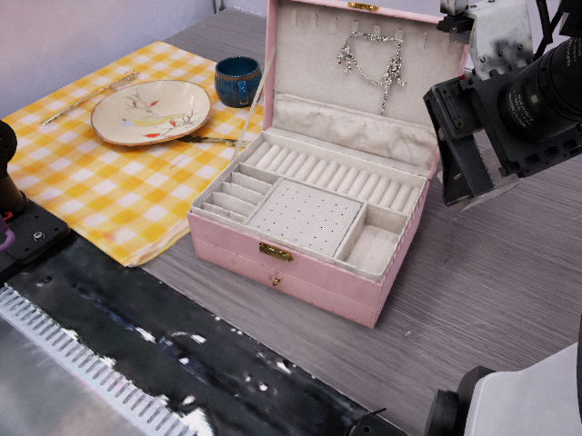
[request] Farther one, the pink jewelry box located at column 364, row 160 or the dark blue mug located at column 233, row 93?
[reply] the dark blue mug
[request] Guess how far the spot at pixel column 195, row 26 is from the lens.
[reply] 1071 millimetres
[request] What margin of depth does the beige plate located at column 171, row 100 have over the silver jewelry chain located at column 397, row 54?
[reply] 310 millimetres
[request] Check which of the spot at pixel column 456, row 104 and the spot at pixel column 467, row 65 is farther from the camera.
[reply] the spot at pixel column 467, row 65
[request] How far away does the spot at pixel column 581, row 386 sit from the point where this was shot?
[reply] 84 millimetres
